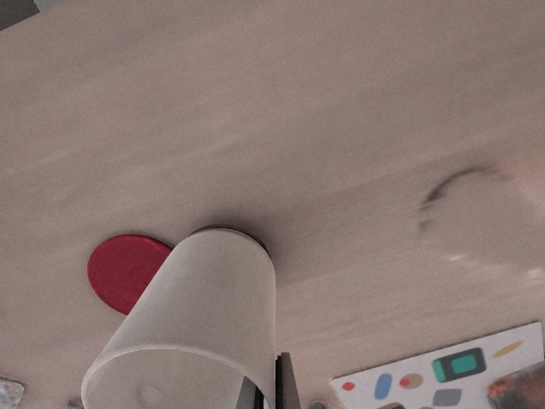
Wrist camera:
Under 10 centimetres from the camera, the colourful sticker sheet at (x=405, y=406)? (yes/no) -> No.
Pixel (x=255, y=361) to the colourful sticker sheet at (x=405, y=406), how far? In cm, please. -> 28.2 centimetres.
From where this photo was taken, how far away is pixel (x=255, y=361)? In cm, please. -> 12.5 centimetres.
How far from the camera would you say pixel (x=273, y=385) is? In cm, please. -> 13.3 centimetres.
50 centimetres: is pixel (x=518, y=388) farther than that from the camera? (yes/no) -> No.
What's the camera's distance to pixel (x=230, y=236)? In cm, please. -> 19.2 centimetres.
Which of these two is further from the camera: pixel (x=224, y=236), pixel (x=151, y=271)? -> Pixel (x=151, y=271).
